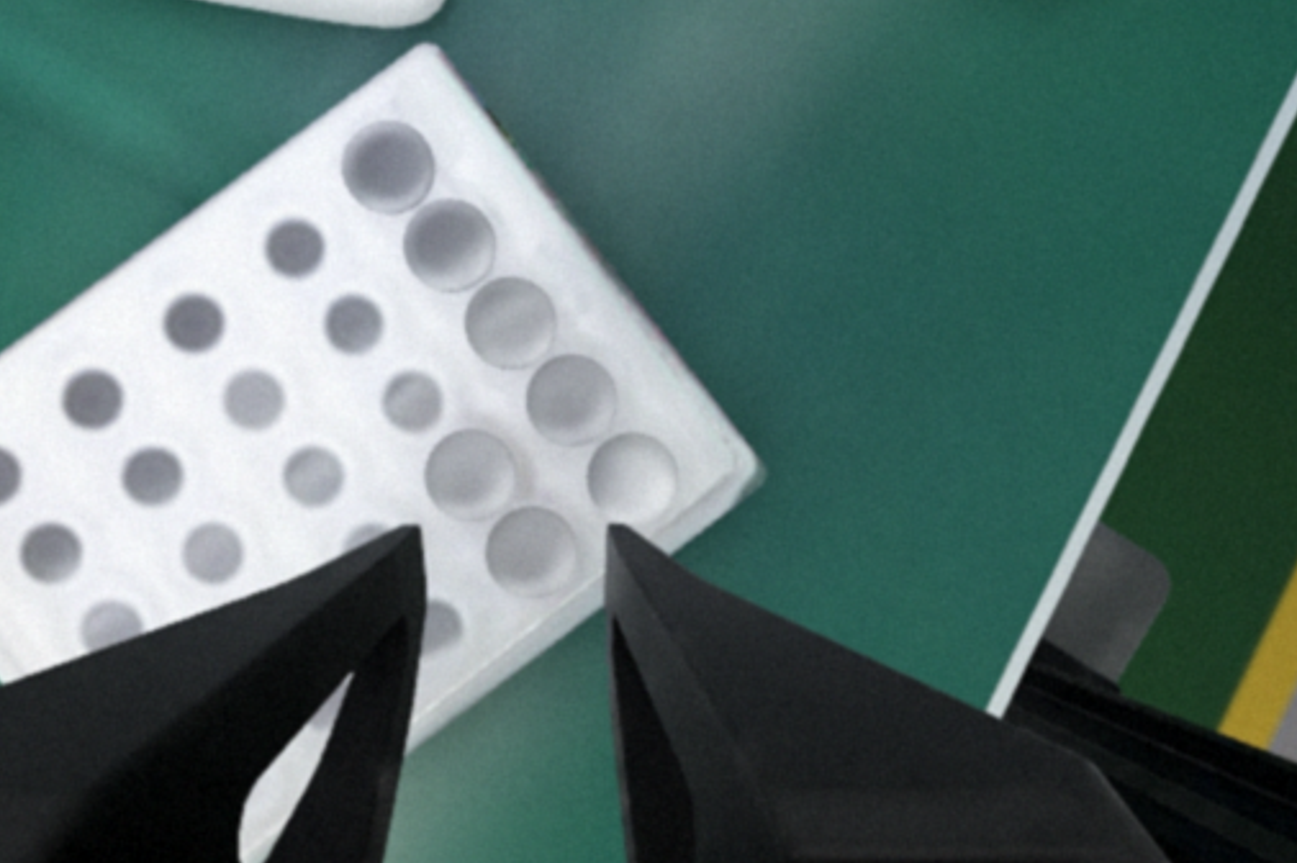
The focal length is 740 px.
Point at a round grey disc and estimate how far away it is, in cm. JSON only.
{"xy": [530, 556], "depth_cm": 16.0}
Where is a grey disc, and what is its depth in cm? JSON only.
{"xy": [520, 324], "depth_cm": 16.0}
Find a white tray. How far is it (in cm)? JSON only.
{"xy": [106, 530], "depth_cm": 16.0}
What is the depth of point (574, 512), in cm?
16.2
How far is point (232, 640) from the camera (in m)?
0.059
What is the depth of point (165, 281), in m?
0.160
